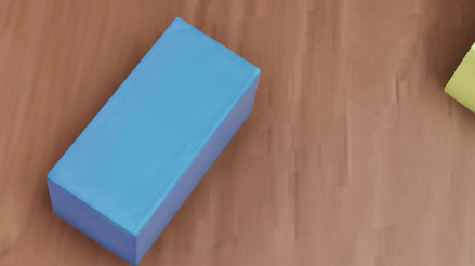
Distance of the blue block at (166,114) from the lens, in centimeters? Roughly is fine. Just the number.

29

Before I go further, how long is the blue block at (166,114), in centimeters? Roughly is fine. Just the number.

6

